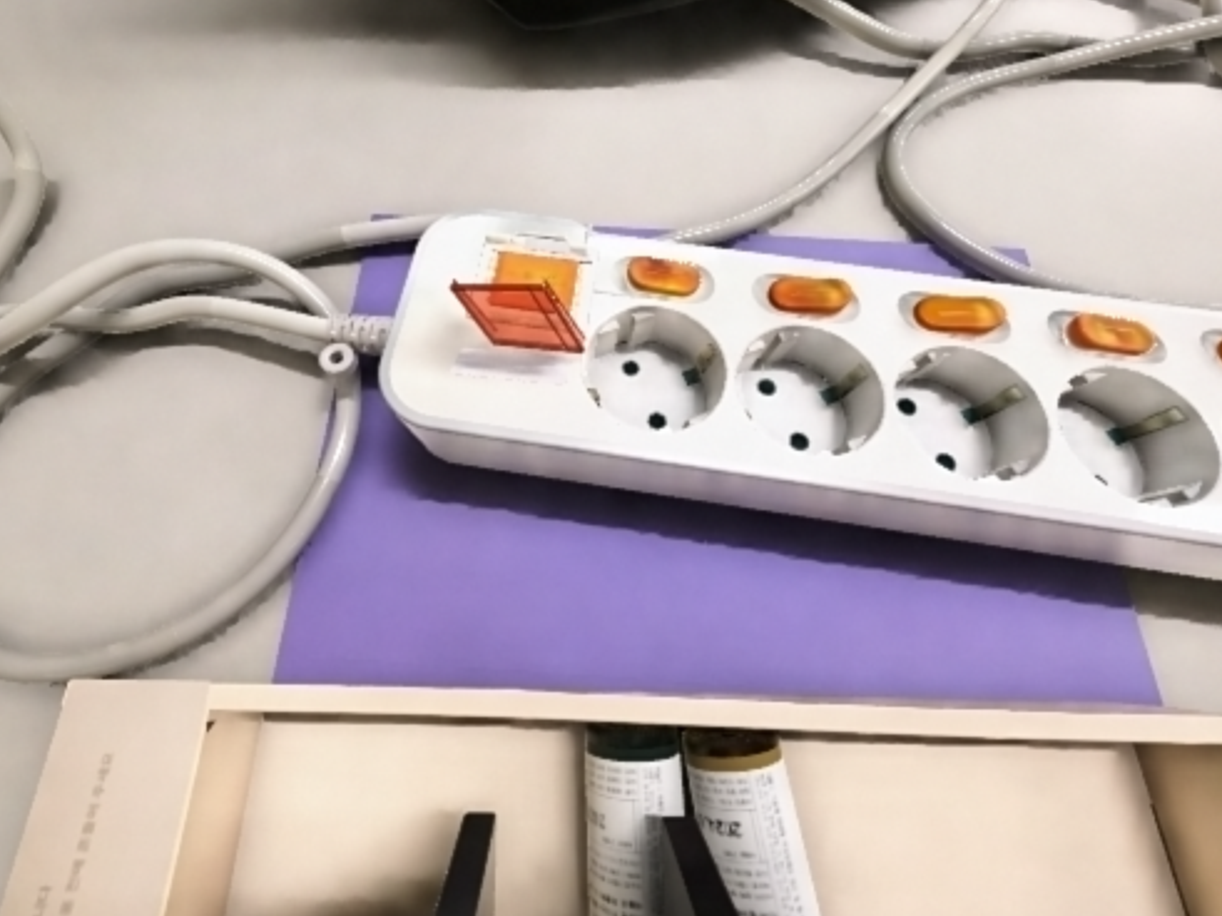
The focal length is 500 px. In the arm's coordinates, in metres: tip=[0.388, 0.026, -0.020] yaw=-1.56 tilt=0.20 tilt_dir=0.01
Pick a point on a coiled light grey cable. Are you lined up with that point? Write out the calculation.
Coiled light grey cable: at (1, 334)
Where the gripper would land: (575, 812)
Offset right in the picture: about -0.178 m
Offset up in the picture: about 0.132 m
Picture right, in the arm's axes = (cos(yaw), sin(yaw)) = (cos(-1.56), sin(-1.56)) = (0.011, -1.000)
Picture up, in the arm's axes = (-sin(yaw), cos(yaw)) = (1.000, 0.011)
Move = offset right * picture right + offset up * picture up = -0.178 * (0.011, -1.000) + 0.132 * (1.000, 0.011) = (0.130, 0.179) m
Target = tip + move = (0.388, 0.026) + (0.130, 0.179) = (0.518, 0.205) m
Distance to move = sqrt(0.130^2 + 0.179^2) = 0.221 m
Lined up (within 0.02 m)? 0.221 >= 0.02, so no
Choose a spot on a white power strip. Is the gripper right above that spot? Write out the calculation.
White power strip: at (869, 392)
Where the gripper would land: (575, 812)
Offset right in the picture: about 0.082 m
Offset up in the picture: about 0.109 m
Picture right, in the arm's axes = (cos(yaw), sin(yaw)) = (cos(-1.56), sin(-1.56)) = (0.011, -1.000)
Picture up, in the arm's axes = (-sin(yaw), cos(yaw)) = (1.000, 0.011)
Move = offset right * picture right + offset up * picture up = 0.082 * (0.011, -1.000) + 0.109 * (1.000, 0.011) = (0.110, -0.081) m
Target = tip + move = (0.388, 0.026) + (0.110, -0.081) = (0.498, -0.055) m
Distance to move = sqrt(0.110^2 + (-0.081)^2) = 0.137 m
Lined up (within 0.02 m)? 0.137 >= 0.02, so no
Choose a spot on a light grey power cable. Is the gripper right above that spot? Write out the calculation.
Light grey power cable: at (1215, 38)
Where the gripper would land: (575, 812)
Offset right in the picture: about 0.289 m
Offset up in the picture: about 0.292 m
Picture right, in the arm's axes = (cos(yaw), sin(yaw)) = (cos(-1.56), sin(-1.56)) = (0.011, -1.000)
Picture up, in the arm's axes = (-sin(yaw), cos(yaw)) = (1.000, 0.011)
Move = offset right * picture right + offset up * picture up = 0.289 * (0.011, -1.000) + 0.292 * (1.000, 0.011) = (0.295, -0.286) m
Target = tip + move = (0.388, 0.026) + (0.295, -0.286) = (0.683, -0.260) m
Distance to move = sqrt(0.295^2 + (-0.286)^2) = 0.411 m
Lined up (within 0.02 m)? 0.411 >= 0.02, so no
